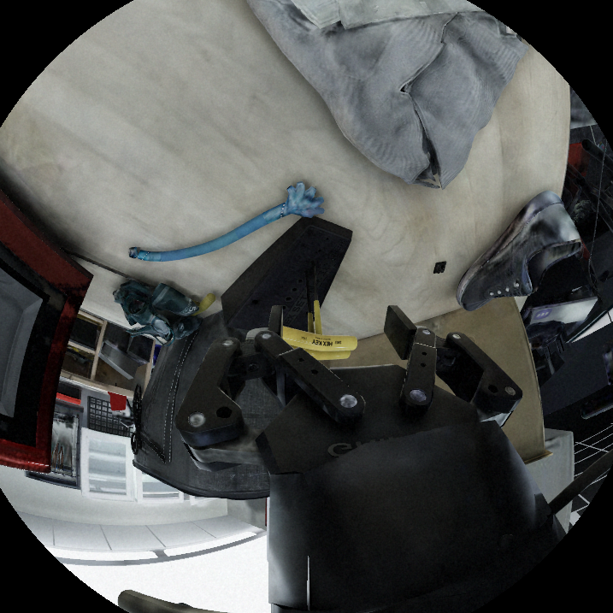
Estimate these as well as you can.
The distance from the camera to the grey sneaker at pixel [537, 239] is 7 inches.
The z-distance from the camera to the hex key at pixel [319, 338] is 8 inches.
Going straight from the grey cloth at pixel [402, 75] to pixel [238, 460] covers 8 inches.
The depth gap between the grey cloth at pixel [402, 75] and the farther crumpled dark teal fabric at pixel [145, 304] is 8 inches.
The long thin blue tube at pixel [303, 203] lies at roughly 8 inches from the camera.
